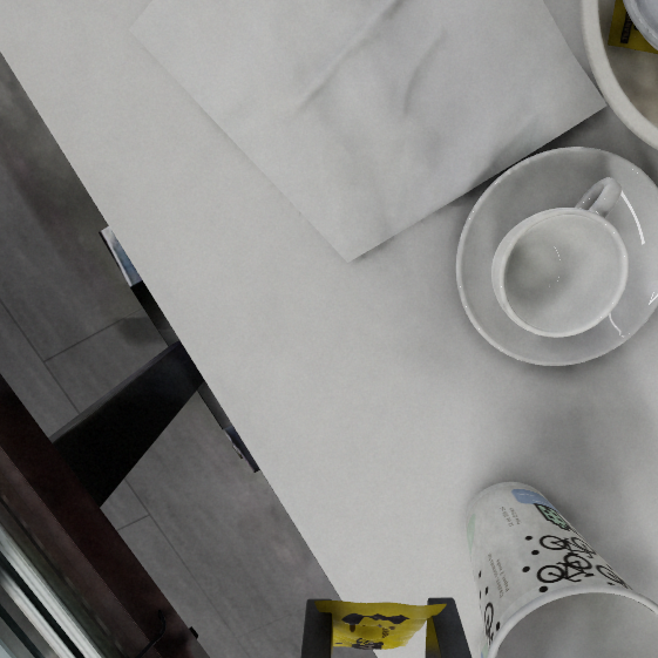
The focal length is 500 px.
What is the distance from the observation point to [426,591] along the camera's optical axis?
1.152 feet

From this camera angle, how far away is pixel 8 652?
0.473 m

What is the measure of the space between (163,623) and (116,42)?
1.748 ft

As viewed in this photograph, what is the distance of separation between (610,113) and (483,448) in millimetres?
212

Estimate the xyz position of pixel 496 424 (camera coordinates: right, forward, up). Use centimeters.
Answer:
(10.9, 32.0, -6.2)

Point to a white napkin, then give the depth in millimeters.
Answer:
(313, 93), 275 millimeters

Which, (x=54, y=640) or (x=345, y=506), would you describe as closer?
(x=345, y=506)

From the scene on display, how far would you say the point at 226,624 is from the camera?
54.73 inches

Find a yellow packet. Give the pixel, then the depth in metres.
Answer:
[395, 632], 0.151 metres

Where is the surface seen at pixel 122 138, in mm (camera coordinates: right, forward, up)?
(-117, 289, 108)

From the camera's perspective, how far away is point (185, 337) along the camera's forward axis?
1.031 feet

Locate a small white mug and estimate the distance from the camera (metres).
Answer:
(584, 263), 0.270 metres

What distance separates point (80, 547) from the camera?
49.3 cm

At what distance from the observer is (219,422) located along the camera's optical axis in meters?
1.104

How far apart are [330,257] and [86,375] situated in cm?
111.7

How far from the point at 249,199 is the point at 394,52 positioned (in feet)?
0.370

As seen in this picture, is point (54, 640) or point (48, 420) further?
point (48, 420)

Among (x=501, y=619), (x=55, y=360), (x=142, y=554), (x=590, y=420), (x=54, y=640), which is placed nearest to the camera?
(x=501, y=619)

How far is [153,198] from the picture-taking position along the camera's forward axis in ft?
0.970

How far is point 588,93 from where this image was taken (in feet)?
0.881
